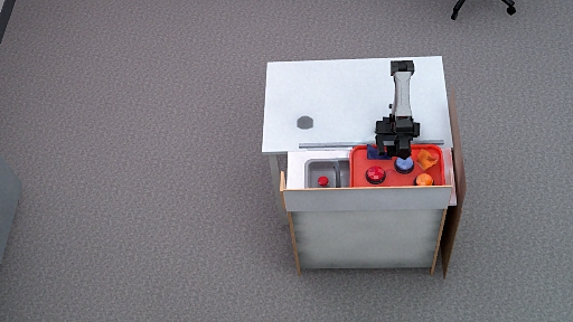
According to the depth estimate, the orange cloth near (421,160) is 3.0 metres from the camera.
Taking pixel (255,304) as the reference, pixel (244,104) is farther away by 0.7 metres.
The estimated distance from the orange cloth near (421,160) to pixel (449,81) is 1.4 metres.
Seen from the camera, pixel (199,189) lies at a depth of 4.0 metres.
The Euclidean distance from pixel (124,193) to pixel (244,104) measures 0.9 metres.
